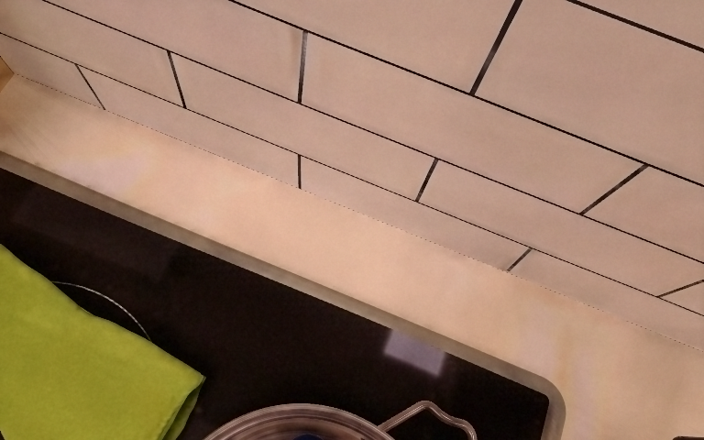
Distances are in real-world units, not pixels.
### How far would I have to move to get from the point at x=542, y=103 to the point at x=45, y=236 in a straight line?
199 mm

### I need to know: is the point at x=542, y=103 over 210 mm from the camera?
no

### What distance is the point at x=500, y=301 from the camera at?
240 mm

### Which has more distance from the camera: the point at x=342, y=79 or the point at x=675, y=332?
the point at x=675, y=332

